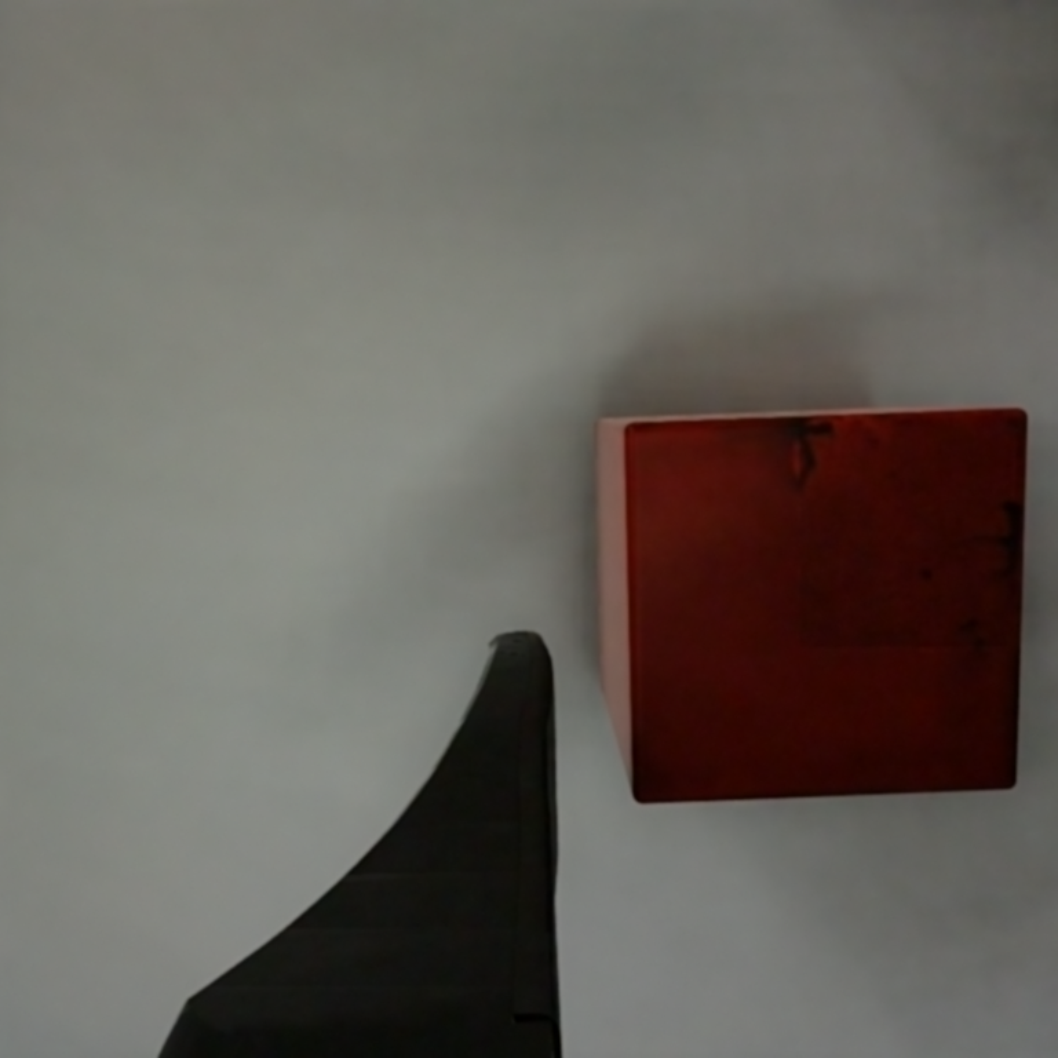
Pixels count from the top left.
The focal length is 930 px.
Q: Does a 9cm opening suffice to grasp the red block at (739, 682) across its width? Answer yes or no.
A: Yes.
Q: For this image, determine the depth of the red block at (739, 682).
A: 11.6cm.
